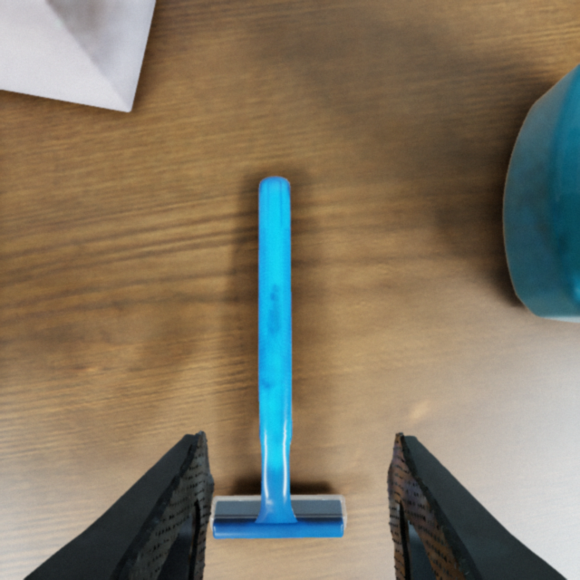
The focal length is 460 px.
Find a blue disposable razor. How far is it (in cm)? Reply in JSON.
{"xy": [273, 321], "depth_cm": 13.8}
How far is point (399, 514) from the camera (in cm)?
8.2
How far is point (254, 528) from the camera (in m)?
0.138
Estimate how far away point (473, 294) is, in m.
0.156
